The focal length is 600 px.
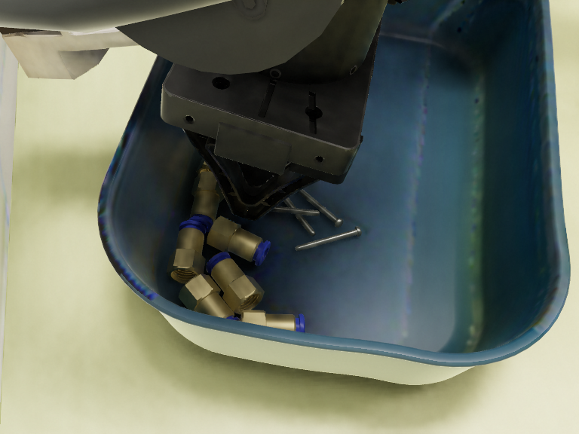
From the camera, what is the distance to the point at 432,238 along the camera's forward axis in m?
0.291

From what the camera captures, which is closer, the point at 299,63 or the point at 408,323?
the point at 299,63

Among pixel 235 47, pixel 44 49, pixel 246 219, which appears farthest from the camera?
pixel 246 219

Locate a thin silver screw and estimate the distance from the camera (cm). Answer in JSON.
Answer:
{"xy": [281, 210], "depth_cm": 29.1}

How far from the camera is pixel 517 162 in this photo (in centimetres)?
26.6

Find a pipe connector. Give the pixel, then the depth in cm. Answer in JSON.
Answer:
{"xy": [231, 238], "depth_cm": 27.2}

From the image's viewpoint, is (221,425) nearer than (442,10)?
Yes

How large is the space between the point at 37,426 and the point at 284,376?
0.102m

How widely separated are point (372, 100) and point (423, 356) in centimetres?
18.5

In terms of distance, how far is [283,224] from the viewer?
292 millimetres

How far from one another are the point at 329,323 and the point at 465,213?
0.092m

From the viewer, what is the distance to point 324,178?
210 millimetres

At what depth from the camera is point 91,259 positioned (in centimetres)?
28.1

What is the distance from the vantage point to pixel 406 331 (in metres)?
0.265

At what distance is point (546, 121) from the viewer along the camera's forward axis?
0.248 metres

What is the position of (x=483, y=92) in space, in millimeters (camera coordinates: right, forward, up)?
(109, 335, 70)

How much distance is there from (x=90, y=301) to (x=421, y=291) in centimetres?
15.1

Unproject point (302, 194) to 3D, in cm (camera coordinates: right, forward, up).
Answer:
(0.7, 29.9, 1.1)

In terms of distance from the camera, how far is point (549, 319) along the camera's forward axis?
199 millimetres
